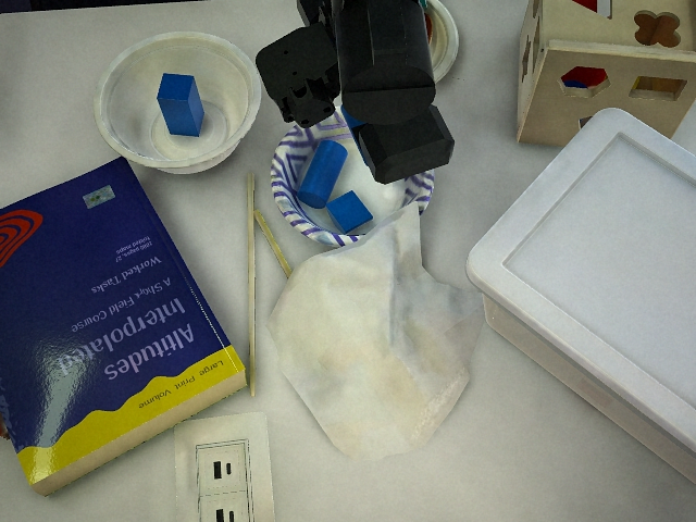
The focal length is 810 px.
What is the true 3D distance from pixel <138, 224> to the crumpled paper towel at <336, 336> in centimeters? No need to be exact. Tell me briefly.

Around 20 cm, point to point.

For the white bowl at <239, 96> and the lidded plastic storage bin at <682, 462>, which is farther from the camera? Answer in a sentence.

I'd go with the white bowl.

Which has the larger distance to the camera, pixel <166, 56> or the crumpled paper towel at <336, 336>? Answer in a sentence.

The farther one is pixel <166, 56>.

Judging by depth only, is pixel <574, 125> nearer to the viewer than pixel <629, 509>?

no

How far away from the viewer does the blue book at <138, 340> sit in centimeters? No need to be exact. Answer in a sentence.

I'd say 67 cm.

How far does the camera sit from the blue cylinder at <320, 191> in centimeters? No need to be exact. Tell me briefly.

74 cm, roughly.

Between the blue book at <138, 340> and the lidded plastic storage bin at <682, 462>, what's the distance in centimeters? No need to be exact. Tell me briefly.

roughly 44 cm

